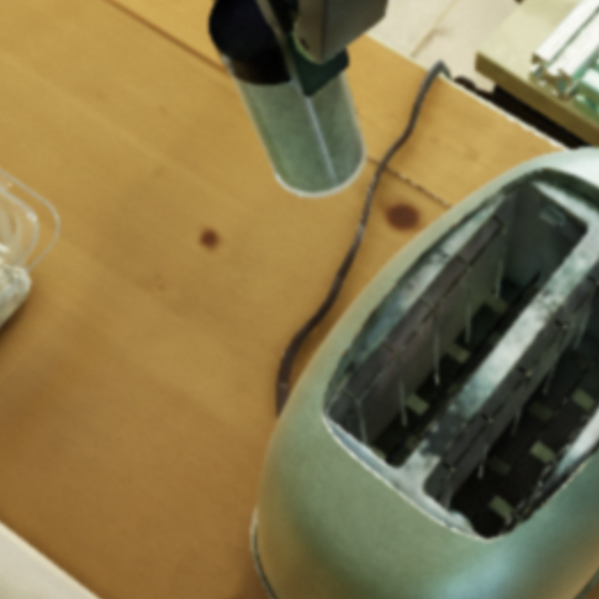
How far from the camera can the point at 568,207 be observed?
469 millimetres

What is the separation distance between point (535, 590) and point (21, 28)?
528 mm

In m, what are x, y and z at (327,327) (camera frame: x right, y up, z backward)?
(0.018, -0.017, -0.646)

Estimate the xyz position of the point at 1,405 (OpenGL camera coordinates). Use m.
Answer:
(-0.171, -0.061, -0.645)

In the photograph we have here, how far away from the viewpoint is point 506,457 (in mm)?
544

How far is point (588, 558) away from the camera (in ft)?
1.472

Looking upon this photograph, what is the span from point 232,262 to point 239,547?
17.5 centimetres

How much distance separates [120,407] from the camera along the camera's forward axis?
2.091ft

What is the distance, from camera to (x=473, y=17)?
1.833 metres

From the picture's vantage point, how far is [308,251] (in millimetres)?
667

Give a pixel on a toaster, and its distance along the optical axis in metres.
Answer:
(423,414), 0.517 metres

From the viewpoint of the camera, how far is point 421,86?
68.5 centimetres

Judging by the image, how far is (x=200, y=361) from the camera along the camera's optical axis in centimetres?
64.4

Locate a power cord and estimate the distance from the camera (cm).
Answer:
(288, 354), 62.8 cm
